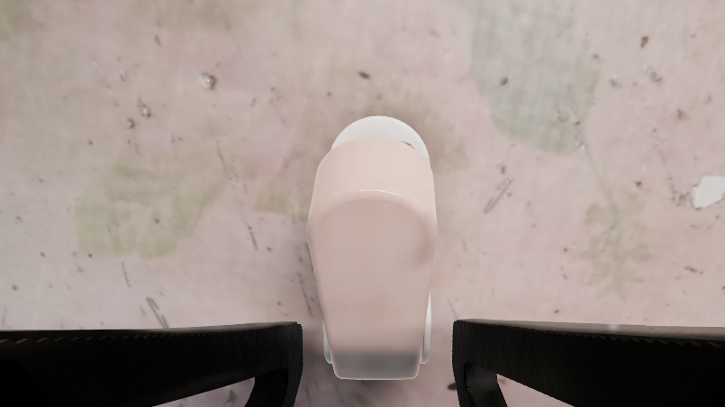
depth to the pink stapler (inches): 2
